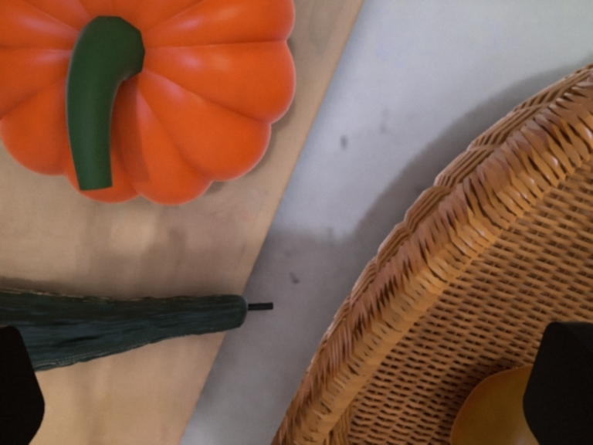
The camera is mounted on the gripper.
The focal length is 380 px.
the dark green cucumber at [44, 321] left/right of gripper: Left.
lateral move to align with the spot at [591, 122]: Right 7.2 centimetres.
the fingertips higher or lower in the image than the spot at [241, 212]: Lower.
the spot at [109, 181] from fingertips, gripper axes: Left 3.5 centimetres, up 2.5 centimetres and forward 1.1 centimetres.
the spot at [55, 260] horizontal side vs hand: Left.
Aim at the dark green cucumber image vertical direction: Down.
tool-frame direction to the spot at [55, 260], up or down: Down.
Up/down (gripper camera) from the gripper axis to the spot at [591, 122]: Up.
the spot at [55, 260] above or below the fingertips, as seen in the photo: Above.
